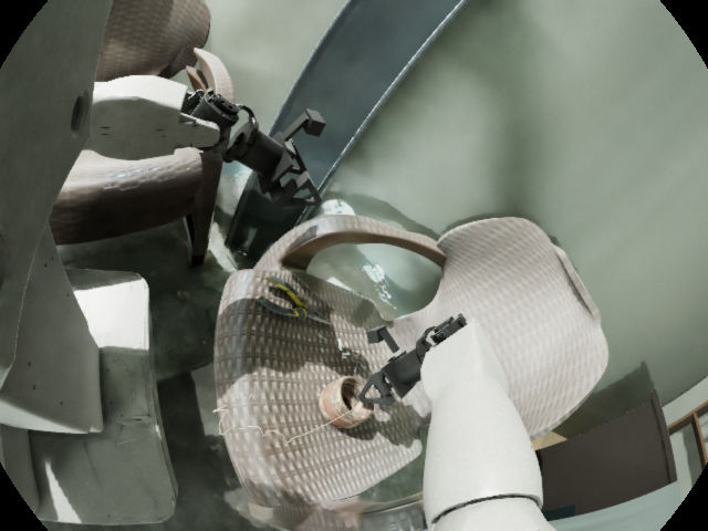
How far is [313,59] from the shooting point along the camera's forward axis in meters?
0.533

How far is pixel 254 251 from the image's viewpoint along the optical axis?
100.1cm

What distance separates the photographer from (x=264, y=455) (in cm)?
34.3

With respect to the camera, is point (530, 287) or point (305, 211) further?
point (305, 211)

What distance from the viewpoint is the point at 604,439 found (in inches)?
28.89

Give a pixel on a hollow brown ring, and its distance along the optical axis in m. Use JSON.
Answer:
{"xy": [337, 407], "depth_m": 0.461}

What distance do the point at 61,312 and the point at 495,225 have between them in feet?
2.774

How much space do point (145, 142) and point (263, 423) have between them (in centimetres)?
43.3

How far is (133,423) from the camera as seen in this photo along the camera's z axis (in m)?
0.317

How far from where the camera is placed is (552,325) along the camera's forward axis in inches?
21.98

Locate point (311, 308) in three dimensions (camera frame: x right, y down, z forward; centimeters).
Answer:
(-9.2, 9.2, 59.3)

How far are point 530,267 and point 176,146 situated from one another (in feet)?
2.565

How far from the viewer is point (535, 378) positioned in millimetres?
513

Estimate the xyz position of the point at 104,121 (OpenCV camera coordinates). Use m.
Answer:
(-0.286, -0.166, 0.197)

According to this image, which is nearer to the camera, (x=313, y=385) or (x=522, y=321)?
(x=313, y=385)

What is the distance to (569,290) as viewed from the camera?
1.852 feet

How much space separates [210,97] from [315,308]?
1.556 ft

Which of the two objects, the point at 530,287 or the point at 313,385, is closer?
the point at 313,385
